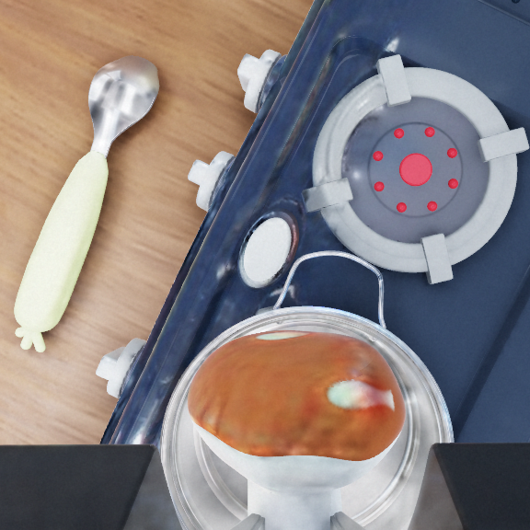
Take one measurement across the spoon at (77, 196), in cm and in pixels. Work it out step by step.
True span: about 14.2 cm
Edges: (18, 336), (138, 56)
Apparent span = sqrt((138 - 18)^2 + (336 - 56)^2) = 305 px
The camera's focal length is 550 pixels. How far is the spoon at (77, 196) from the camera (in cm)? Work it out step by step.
Depth = focal length * true span / apparent span = 550 * 14.2 / 305 = 25.6 cm
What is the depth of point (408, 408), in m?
0.214
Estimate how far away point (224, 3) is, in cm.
26.2
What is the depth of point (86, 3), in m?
0.262
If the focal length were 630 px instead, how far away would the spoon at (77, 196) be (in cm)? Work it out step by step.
Depth = focal length * true span / apparent span = 630 * 14.2 / 305 = 29.3 cm
